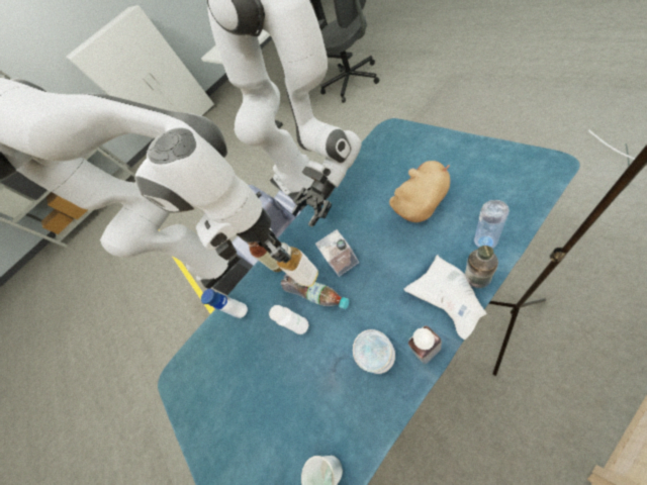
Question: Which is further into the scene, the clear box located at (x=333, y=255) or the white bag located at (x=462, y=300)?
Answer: The clear box sits farther back.

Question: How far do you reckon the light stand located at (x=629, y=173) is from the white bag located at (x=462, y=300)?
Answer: Approximately 37.7 cm.

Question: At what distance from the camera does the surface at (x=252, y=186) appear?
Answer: About 122.6 cm from the camera.

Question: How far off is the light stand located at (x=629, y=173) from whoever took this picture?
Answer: 40.3 cm from the camera.

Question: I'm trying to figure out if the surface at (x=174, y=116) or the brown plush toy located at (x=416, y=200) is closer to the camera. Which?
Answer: The surface at (x=174, y=116) is in front.

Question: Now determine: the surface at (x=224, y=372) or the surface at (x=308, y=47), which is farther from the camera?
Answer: The surface at (x=224, y=372) is the more distant one.

